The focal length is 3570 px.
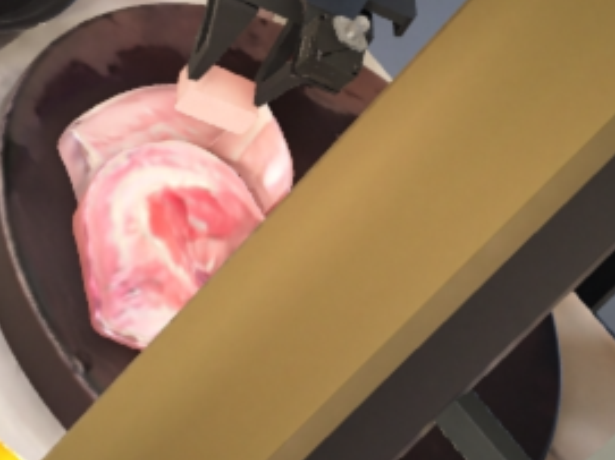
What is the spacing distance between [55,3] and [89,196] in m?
0.11

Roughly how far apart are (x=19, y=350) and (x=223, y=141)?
0.16 metres

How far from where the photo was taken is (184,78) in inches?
69.12

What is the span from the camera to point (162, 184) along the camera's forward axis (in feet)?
5.78

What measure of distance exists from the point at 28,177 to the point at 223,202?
9.8 cm

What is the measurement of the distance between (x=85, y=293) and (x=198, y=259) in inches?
2.36

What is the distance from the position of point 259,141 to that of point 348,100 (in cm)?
12.7

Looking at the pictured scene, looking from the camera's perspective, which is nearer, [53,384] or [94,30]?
[53,384]

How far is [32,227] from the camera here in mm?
1755

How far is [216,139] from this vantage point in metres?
1.80

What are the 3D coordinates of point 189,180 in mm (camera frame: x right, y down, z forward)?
(-59, -25, 1769)

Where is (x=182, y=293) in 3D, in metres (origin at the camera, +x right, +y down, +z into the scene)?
(-0.061, 0.031, 1.746)

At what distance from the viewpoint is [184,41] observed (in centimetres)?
188.8

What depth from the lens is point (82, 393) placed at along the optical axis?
1.72m

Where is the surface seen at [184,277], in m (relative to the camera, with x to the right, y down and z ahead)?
(-0.060, 0.023, 1.751)

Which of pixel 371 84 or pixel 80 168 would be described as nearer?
pixel 80 168

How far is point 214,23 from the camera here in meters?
1.70

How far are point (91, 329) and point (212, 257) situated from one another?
7.6 cm

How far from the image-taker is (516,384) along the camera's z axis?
1874mm

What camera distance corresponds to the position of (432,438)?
1.82 meters

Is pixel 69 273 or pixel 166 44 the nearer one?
pixel 69 273
